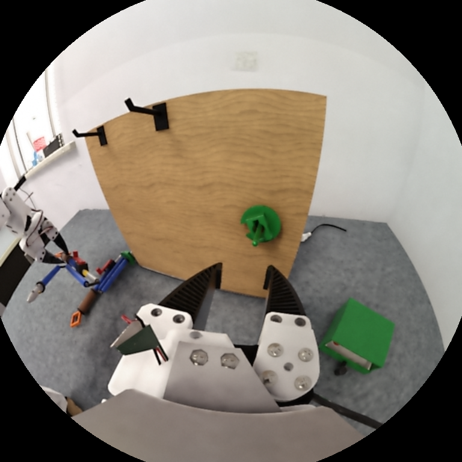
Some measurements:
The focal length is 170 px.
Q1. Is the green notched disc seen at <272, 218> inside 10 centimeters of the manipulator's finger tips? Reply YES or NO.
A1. YES

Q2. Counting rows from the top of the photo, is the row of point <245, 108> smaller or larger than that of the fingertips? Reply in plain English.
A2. The row number is smaller for point <245, 108>.

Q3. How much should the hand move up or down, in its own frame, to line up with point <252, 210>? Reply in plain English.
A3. In the tool frame, the vertical correction needed to align with point <252, 210> is 3 centimeters up.

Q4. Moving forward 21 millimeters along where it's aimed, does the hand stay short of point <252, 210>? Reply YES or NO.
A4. YES

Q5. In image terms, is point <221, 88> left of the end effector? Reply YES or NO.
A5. YES

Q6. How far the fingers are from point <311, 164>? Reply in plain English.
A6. From the fingertips, the distance to point <311, 164> comes to 9 centimeters.

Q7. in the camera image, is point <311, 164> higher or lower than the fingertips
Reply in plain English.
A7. In the camera image, point <311, 164> appears higher than the fingertips.

